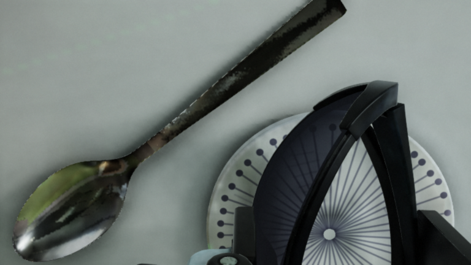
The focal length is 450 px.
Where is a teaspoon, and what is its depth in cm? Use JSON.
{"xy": [54, 205], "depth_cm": 19.1}
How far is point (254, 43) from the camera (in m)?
0.18
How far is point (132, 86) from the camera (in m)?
0.19
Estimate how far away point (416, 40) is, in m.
0.18
